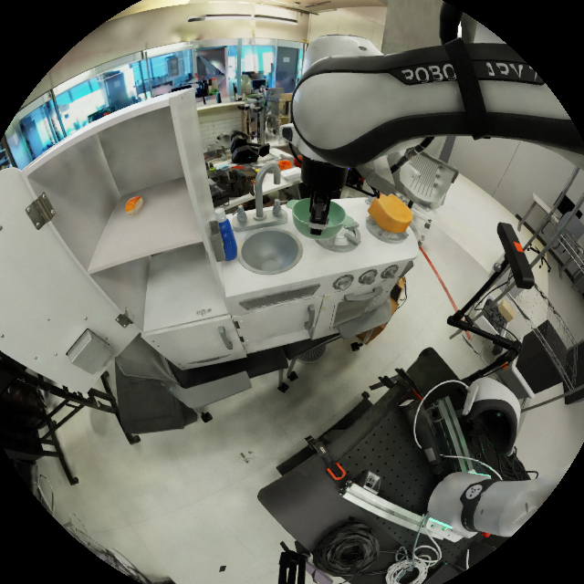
Q1. i need the depth for the cabinet door at pixel (255, 328)
A) 291.3 cm B) 29.0 cm C) 62.5 cm D) 135.0 cm
A1. C)

Q2. Distance of the surface at (326, 381) from the lens?
A) 120.6 cm B) 56.8 cm
A2. A)

Q3. Find the distance between the surface at (234, 412) and the camera.
A) 54.3 cm B) 152.1 cm C) 107.9 cm D) 76.6 cm
A3. C)

Q4. Which object has the greater depth, the surface at (150, 466) or the surface at (419, 100)?
A) the surface at (150, 466) B) the surface at (419, 100)
A4. A)

Q5. Quick one: the surface at (277, 485) or the surface at (296, 193), which is farther out from the camera?
A) the surface at (277, 485) B) the surface at (296, 193)
A5. B)

